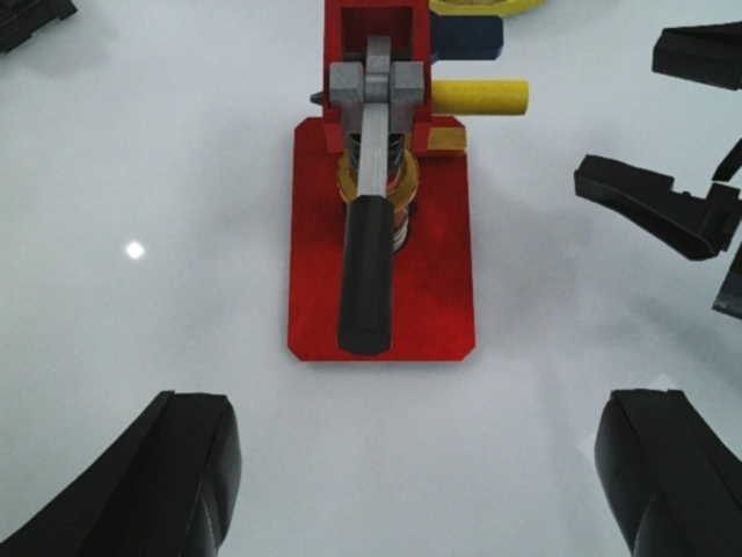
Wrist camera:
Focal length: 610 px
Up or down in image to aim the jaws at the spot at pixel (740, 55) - Up
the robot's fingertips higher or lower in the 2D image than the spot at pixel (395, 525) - Higher
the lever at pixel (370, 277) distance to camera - 18.2 cm
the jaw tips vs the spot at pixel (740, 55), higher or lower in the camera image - Lower
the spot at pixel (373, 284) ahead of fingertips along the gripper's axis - 7.0 cm
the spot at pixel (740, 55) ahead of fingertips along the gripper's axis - 21.4 cm
